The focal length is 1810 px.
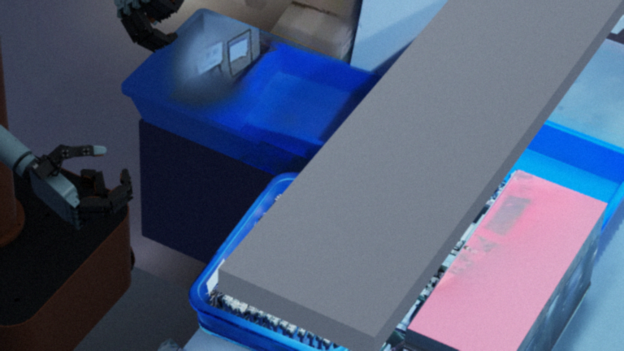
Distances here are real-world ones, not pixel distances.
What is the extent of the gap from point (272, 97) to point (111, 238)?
515 mm

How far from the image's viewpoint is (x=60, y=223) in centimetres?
394.1

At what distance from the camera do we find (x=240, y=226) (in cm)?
323.5

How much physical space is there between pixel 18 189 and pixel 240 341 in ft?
3.53

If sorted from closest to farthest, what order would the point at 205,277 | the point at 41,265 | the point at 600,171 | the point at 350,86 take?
the point at 205,277 → the point at 600,171 → the point at 41,265 → the point at 350,86

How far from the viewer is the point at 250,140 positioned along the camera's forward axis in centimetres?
389.0

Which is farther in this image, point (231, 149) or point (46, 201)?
point (231, 149)

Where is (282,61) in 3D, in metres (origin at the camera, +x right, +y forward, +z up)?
(-0.068, 4.159, 0.262)

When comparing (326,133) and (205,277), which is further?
(326,133)

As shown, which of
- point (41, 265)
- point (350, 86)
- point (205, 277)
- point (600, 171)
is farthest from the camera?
point (350, 86)

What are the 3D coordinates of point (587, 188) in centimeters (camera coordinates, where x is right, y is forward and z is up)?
(52.3, 345.2, -2.6)

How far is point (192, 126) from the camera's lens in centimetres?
398.8

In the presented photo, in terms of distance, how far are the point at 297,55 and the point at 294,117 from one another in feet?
0.48

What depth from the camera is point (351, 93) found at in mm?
4104

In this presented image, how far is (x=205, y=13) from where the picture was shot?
421.1cm

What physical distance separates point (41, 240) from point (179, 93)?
496 millimetres

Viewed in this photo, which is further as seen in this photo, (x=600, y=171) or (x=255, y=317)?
(x=600, y=171)

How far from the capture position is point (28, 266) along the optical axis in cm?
384.3

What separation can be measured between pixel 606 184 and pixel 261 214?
676mm

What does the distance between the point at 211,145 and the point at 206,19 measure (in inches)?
14.14

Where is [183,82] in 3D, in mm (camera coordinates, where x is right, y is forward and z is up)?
(-297, 4178, 214)

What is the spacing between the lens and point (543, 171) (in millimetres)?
3482

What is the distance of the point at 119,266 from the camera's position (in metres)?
4.02
